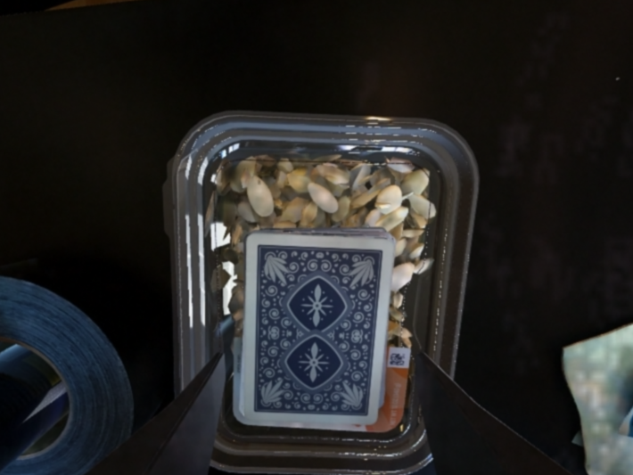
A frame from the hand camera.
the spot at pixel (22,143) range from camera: 7.3 in.
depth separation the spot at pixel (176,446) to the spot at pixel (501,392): 6.0 in.
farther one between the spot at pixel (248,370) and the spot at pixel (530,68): The spot at pixel (530,68).
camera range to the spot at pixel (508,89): 7.5 in.
